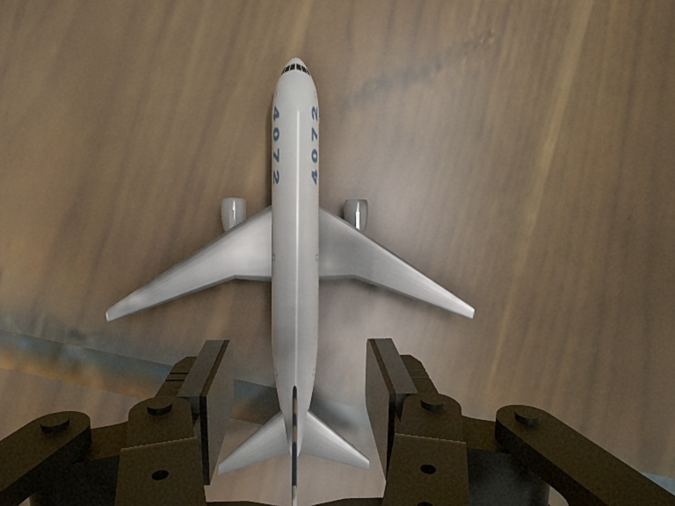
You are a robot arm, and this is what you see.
### Along the hand's up/down axis, how far is the toy aeroplane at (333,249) from the gripper's pointing line, in centimeters?
up: 2.7 centimetres

### For a straight-on approach to the point at (449,150), what lateral and vertical repositioning does the gripper need first, in centimeters?
right: 5.8 centimetres; up: 6.2 centimetres

### What is the forward (approach-axis) distance from the jaw tips to the toy aeroplane, in centimeters?
approximately 4.7 centimetres

